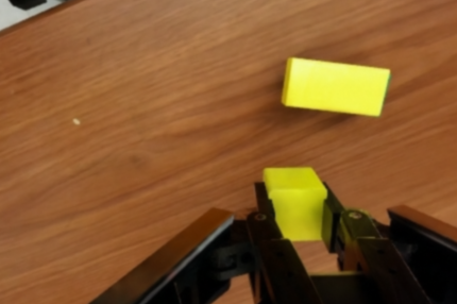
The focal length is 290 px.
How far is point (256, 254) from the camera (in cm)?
10.0
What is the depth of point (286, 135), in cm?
23.1
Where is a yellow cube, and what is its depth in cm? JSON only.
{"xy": [294, 224], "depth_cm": 14.7}
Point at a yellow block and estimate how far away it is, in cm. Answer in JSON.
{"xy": [304, 81], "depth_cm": 17.5}
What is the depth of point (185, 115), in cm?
22.3
